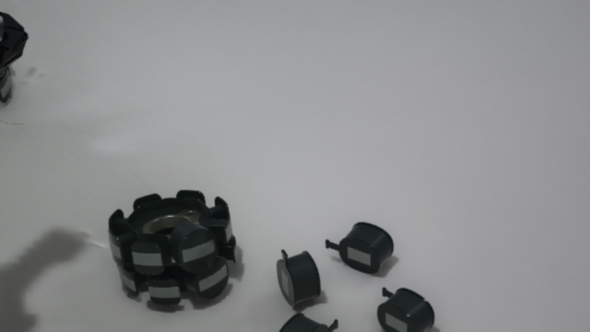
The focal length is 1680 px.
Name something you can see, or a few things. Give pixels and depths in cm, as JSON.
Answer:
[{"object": "loose coil", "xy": [363, 257], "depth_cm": 116.9}]

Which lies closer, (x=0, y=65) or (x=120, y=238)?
(x=0, y=65)

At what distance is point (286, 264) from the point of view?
1.136 m

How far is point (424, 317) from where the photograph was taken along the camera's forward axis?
111.0 centimetres

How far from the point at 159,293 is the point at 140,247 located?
43 mm

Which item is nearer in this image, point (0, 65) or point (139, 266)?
point (0, 65)

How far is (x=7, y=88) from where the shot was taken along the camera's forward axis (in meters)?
1.355

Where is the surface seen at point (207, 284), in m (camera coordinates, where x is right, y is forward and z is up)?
(-0.060, 1.152, -0.081)

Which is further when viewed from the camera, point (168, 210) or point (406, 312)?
point (168, 210)

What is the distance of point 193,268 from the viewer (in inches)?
44.47

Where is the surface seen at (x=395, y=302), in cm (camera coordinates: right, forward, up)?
(6.6, 111.3, -9.1)

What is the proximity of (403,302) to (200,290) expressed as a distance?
5.59 inches

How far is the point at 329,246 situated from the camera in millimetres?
1182

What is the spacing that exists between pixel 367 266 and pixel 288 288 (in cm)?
6.3

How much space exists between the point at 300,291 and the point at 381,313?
58 mm

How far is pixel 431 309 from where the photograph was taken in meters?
1.114

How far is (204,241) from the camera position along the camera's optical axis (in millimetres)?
1127

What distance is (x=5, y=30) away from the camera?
105.5 cm
